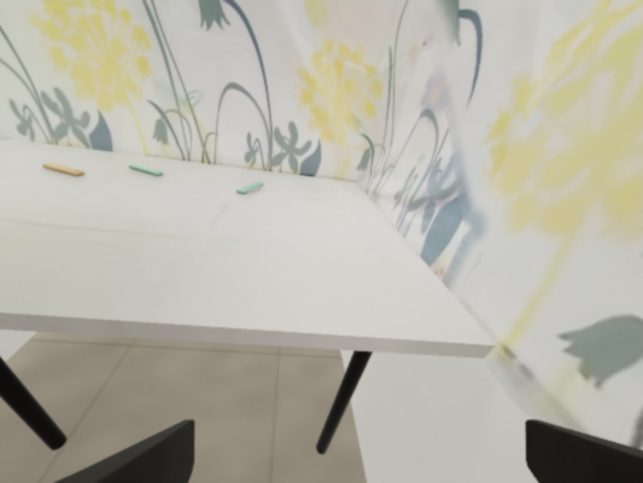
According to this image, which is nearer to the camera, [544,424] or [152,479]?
[152,479]

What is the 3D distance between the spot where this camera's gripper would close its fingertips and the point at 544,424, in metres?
0.05

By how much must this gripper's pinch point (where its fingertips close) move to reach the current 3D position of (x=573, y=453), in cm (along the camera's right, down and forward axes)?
(5.1, -0.8, -0.8)

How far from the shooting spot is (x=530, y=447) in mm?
76

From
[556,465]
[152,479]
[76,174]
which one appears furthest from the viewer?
[76,174]

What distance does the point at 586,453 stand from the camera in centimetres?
6.2

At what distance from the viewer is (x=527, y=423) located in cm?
7.7

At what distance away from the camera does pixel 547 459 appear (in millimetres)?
72

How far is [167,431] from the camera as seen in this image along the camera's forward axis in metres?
0.06

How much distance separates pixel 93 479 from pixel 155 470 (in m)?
0.02

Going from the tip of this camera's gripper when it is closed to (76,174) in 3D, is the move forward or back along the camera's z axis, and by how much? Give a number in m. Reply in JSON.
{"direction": "forward", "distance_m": 0.383}

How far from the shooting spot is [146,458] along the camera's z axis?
47 millimetres

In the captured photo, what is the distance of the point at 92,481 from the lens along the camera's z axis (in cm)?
3.6

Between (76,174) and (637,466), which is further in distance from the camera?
(76,174)

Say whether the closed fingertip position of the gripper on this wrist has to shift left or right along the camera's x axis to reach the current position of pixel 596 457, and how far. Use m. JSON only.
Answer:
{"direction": "right", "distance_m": 0.051}

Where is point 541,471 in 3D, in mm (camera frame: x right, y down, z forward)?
(59, 64, 73)

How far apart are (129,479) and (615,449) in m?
0.10

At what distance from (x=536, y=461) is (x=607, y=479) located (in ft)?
0.06

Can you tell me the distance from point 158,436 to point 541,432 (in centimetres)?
10.2

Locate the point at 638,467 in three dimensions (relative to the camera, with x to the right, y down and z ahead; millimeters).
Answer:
(62, 45, 54)

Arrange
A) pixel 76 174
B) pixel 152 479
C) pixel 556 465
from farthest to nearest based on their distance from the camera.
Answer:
pixel 76 174 > pixel 556 465 > pixel 152 479

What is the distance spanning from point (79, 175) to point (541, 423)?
2.422 ft

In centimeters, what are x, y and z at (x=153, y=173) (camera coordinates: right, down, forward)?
(-42.5, -16.9, 53.7)

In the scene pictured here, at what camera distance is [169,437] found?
55 mm

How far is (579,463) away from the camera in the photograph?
0.06m
